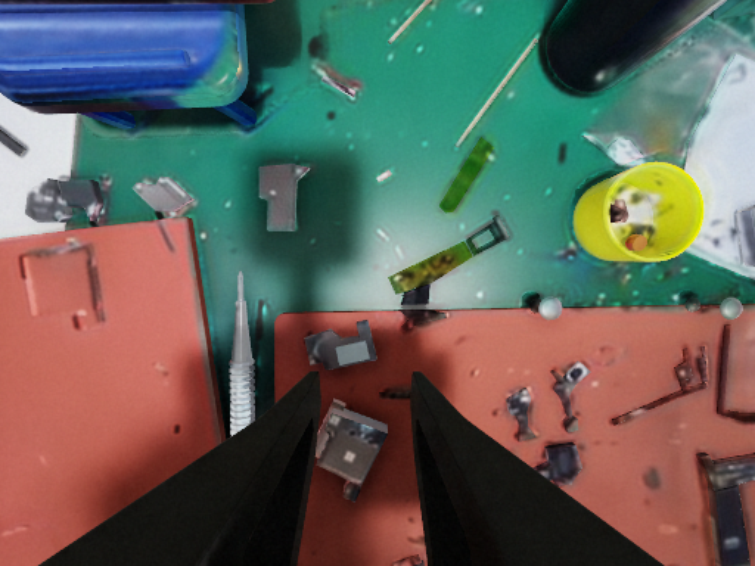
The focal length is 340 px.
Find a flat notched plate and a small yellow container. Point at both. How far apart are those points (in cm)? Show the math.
Flat notched plate: at (280, 183), depth ≈ 15.8 cm
Small yellow container: at (659, 201), depth ≈ 15.4 cm
Offset across the image ≈ 17.5 cm
Depth offset = 15.8 - 15.4 = 0.4 cm
Straight-line distance = sqrt(offset across the image^2 + depth offset^2) = sqrt(17.5^2 + 0.4^2) = 17.5 cm
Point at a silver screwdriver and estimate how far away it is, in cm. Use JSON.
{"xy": [238, 403], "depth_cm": 15.4}
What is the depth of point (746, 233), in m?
0.16
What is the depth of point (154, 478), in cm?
16.0
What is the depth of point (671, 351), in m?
0.16
